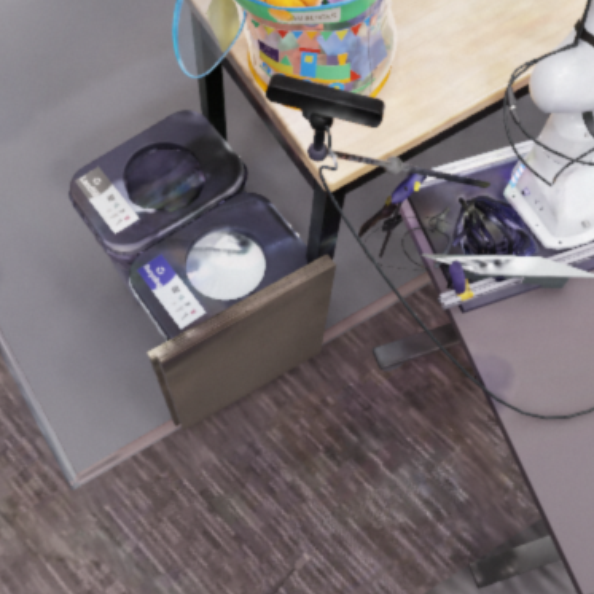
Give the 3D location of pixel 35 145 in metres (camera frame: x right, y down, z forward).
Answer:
(-0.892, -0.517, 2.814)

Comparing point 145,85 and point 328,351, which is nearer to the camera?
point 328,351

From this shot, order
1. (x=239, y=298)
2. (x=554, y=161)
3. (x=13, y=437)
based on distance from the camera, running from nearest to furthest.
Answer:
(x=554, y=161), (x=239, y=298), (x=13, y=437)

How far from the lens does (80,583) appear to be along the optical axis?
7.375ft

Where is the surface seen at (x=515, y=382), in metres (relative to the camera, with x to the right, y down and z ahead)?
(0.410, 0.164, 1.642)

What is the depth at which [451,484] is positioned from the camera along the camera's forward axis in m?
2.406

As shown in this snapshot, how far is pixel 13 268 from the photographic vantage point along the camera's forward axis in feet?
8.617

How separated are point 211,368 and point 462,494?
0.823m

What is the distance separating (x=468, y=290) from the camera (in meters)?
1.656

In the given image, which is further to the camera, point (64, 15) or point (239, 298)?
point (64, 15)

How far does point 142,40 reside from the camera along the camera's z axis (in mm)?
3004

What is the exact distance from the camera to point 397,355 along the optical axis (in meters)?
2.429

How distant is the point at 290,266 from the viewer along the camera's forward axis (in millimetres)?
2086

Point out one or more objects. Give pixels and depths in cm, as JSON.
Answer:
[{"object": "flat rectangular panel", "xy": [226, 349], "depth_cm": 206.8}]

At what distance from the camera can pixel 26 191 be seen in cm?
274.1

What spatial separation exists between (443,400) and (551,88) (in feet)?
4.083

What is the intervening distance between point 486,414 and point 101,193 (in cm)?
126.4

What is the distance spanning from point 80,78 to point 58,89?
0.290 ft
